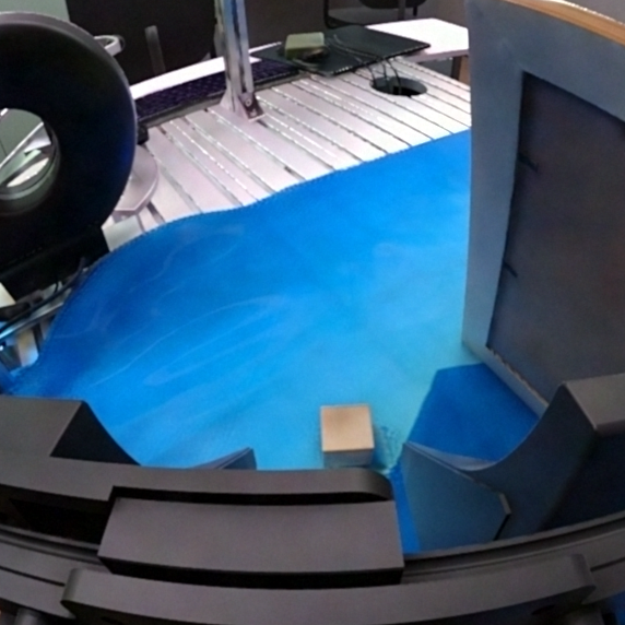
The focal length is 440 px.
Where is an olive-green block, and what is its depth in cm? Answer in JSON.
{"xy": [307, 50], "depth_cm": 72.2}
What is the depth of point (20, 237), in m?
0.327
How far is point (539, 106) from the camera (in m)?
0.125
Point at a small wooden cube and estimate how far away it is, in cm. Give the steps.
Location: (339, 448)
Edge pixels: (321, 436), (372, 434)
Size in pixels = sqrt((372 - 321)^2 + (436 - 434)^2) = 51 px
Physical size: about 3.0 cm
Distance from the camera = focal length * physical size / size in pixels = 440 * 3.0 / 51 = 25.9 cm
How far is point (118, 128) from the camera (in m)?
0.321
